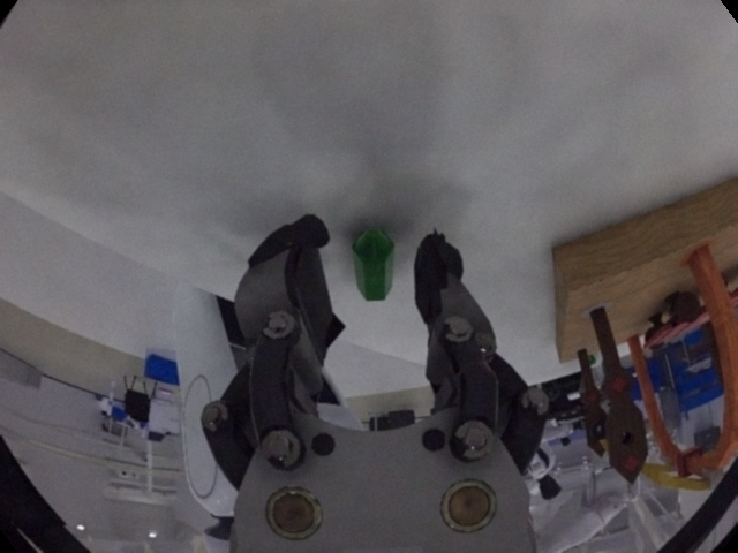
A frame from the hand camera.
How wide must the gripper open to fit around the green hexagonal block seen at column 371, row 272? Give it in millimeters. ~17 millimeters.
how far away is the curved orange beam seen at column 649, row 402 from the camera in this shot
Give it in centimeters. ~20.4 centimeters.
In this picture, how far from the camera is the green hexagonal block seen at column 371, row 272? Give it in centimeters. ~13.2 centimeters.
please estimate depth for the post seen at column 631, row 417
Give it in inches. ~4.6 inches.
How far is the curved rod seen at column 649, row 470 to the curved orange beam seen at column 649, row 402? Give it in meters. ~0.147 meters.
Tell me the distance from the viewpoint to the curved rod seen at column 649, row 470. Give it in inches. ~4.2 inches.
